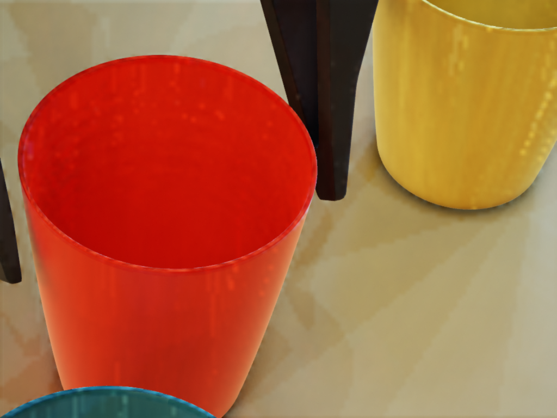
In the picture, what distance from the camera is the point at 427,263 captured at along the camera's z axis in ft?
2.118

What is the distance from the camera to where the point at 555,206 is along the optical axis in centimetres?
66.7

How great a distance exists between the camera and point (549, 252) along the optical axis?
653 mm

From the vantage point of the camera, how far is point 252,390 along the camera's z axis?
1.990 ft

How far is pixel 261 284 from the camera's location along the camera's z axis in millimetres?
540

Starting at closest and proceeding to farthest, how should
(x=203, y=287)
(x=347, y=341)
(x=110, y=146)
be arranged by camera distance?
(x=203, y=287)
(x=110, y=146)
(x=347, y=341)

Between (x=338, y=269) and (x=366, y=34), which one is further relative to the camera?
(x=338, y=269)

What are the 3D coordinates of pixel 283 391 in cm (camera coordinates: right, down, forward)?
(0.1, 5.2, 60.7)

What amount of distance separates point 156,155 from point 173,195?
0.59 inches

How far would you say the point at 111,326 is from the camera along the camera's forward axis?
54.2 cm

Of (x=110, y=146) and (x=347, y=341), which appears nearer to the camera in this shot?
(x=110, y=146)

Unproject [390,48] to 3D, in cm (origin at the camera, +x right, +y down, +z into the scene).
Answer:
(3.3, -4.7, 62.2)

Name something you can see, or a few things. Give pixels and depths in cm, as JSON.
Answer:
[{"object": "red cup", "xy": [129, 216], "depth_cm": 60.3}]

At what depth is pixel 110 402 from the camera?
49.5 cm

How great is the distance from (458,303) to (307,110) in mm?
88

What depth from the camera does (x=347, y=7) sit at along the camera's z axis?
1.811 feet

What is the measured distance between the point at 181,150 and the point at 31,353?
0.244 feet

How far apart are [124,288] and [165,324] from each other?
17 mm
